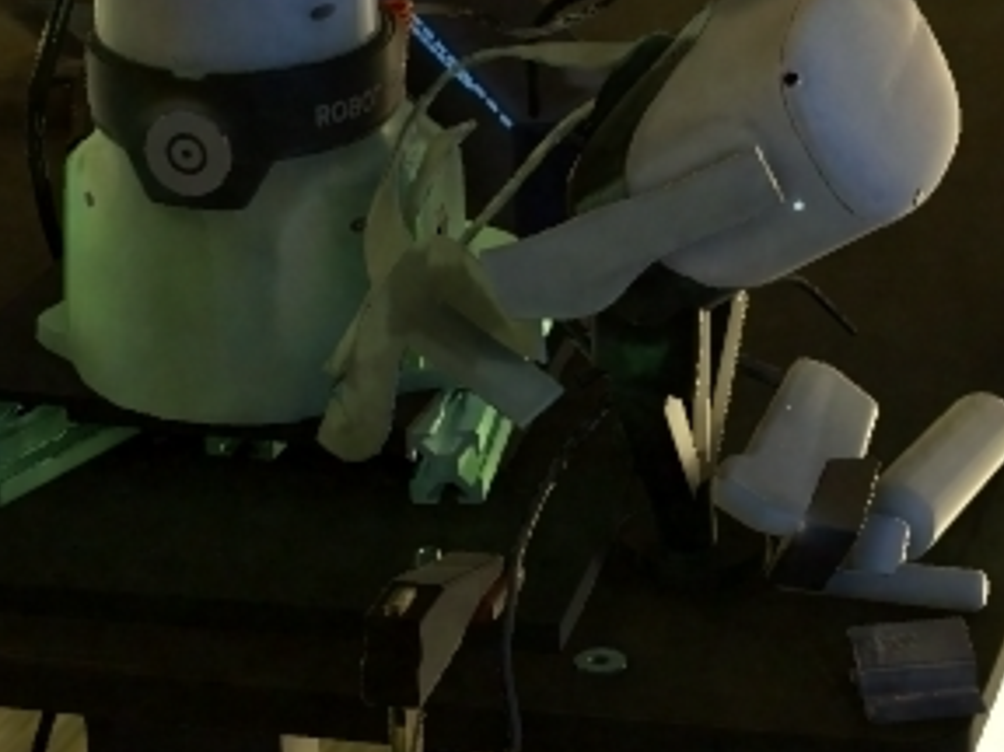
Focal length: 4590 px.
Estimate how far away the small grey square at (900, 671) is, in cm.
172.6
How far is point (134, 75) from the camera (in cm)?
175.2
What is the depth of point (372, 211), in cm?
174.7
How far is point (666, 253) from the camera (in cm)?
164.8
